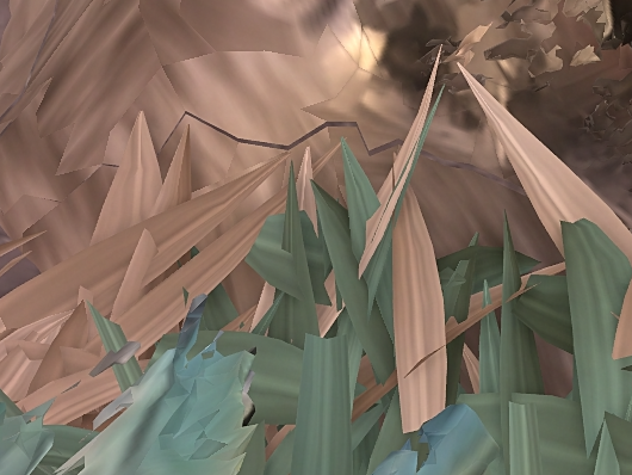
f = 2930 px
The spot at pixel x=61, y=100 sits 2.24 meters from the camera.
From where the picture was taken, the spot at pixel x=320, y=176 is about 2.07 meters away.
From the viewpoint of this photo, the spot at pixel x=502, y=278 is 2.02 meters away.
The picture puts the spot at pixel x=32, y=183 at a depth of 2.24 meters.
